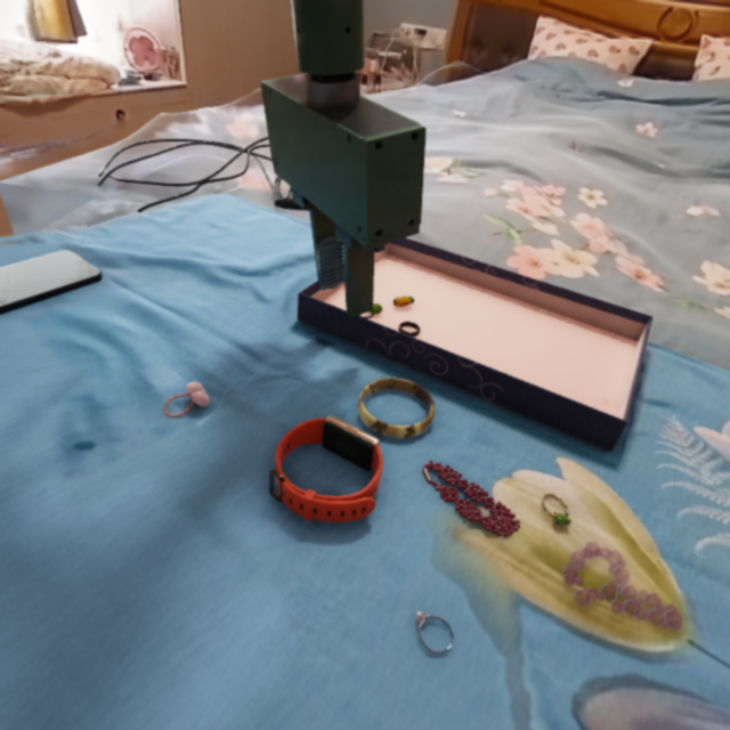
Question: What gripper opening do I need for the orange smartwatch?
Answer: I'd estimate 7.1 centimetres.

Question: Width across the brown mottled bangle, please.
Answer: That'd be about 6.1 centimetres.

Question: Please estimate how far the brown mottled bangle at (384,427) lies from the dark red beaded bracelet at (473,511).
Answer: Best guess: 9.0 centimetres.

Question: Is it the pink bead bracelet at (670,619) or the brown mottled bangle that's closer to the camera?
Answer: Going with the pink bead bracelet.

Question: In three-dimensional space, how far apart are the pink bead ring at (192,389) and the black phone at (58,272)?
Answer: 25.3 centimetres or so.

